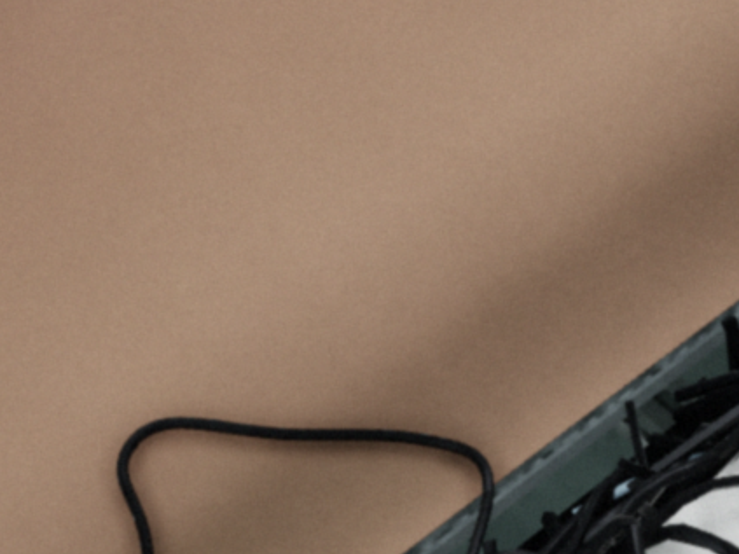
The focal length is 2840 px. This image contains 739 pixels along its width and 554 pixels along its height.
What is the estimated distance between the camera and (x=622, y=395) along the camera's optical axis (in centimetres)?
110.1

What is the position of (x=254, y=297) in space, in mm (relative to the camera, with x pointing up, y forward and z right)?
(-8, 1093, -44)

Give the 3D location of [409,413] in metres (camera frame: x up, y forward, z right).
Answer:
(-0.051, 1.059, 0.015)

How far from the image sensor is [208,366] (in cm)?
107.2

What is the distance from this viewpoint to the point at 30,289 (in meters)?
1.094

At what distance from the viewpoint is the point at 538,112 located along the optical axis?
115.5 centimetres

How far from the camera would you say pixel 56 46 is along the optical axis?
117.4cm

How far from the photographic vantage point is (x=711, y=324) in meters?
1.130

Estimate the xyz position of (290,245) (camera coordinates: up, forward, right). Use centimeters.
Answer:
(1.2, 110.9, -3.1)

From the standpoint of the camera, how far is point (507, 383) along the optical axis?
1069mm

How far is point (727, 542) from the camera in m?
1.019

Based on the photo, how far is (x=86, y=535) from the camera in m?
1.023
